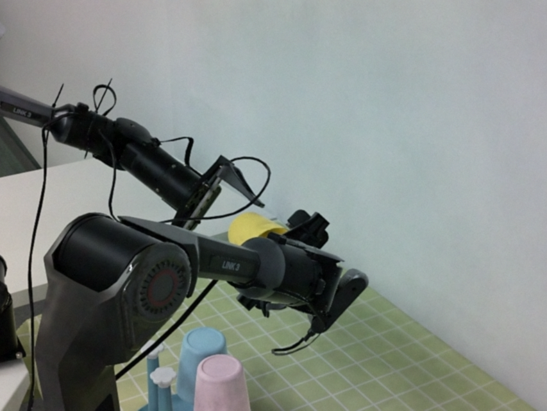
- the surface at (170, 253)-to-surface at (194, 6) depth gap (m): 1.3
- lens-to-surface at (419, 180) distance (m): 1.2
- real distance the surface at (420, 78) to the surface at (320, 393) (m): 0.5
- depth reading for the surface at (299, 331) (m): 1.3
- more distant: the surface at (261, 88) or the surface at (420, 78): surface at (261, 88)
- the surface at (261, 88)–the surface at (194, 6) distance (m): 0.4
